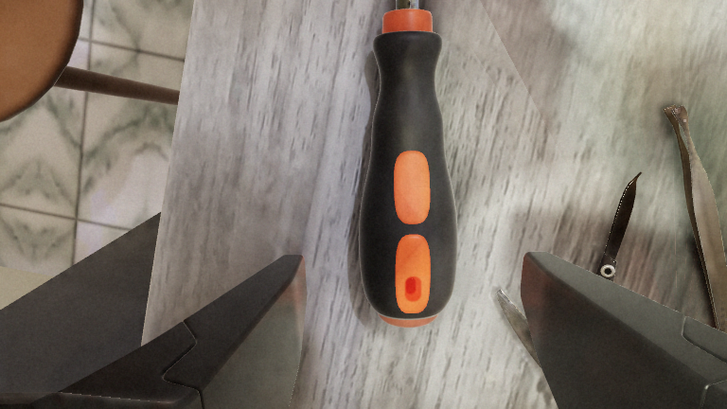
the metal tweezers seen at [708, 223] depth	173mm
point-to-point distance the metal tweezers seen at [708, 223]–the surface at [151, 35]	1061mm
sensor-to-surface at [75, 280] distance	461mm
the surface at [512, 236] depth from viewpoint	181mm
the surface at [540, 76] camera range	169mm
